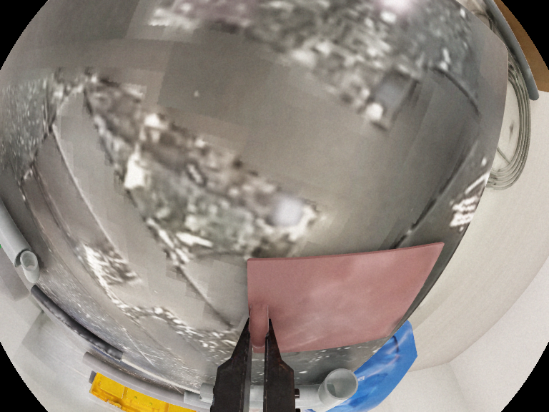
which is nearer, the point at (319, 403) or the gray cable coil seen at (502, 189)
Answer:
The point at (319, 403)
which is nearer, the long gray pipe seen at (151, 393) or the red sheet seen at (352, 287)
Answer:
The red sheet
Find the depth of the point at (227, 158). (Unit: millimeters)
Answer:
67 mm
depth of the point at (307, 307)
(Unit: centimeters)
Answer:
10 cm
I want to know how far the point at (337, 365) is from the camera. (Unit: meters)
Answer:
0.15 m
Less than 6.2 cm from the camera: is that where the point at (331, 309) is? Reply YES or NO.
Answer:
NO
